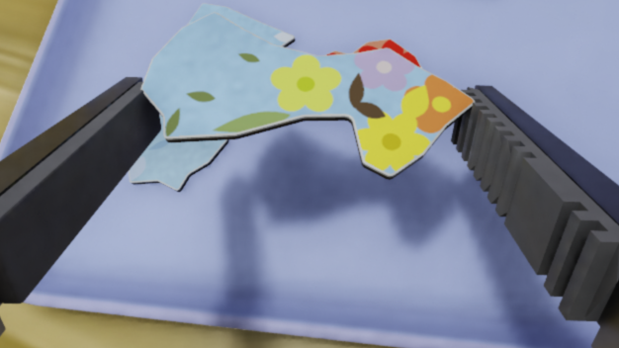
which is nearer, point (175,225) or point (88,144)
Answer:
Point (88,144)
which is nearer, point (532,322) or point (375,42)
Answer:
Point (532,322)
i need the depth for point (199,203)
Use mm.
Answer:
136 millimeters
I need the actual distance from point (532,322) to point (41,105), not the on-screen one. Use mm.
Answer:
169 millimeters
Estimate the distance from the camera to point (41,105). Use mm.
Answer:
152 millimeters
What's the range from the camera to point (617,78)? Use mm.
Answer:
134 millimeters
Point (175,225) and point (88,144): distance? Use mm.
Answer:
71 millimeters
